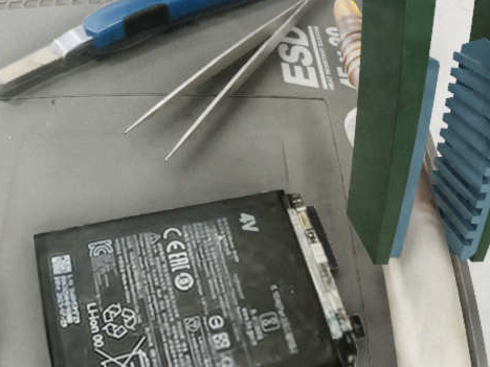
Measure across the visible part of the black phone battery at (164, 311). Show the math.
Real size ≈ 8.9 cm
Endpoints: (44, 331), (334, 284)
Apparent size = √((334 - 44)² + (331 - 284)²) = 294 px
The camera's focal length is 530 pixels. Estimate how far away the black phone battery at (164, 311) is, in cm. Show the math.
Depth = focal length · real size / apparent size = 530 · 8.9 / 294 = 16.0 cm
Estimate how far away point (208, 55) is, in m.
0.210
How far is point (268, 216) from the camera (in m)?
0.167
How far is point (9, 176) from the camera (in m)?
0.183
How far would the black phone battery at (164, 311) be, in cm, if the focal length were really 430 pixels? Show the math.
Depth = focal length · real size / apparent size = 430 · 8.9 / 294 = 13.0 cm
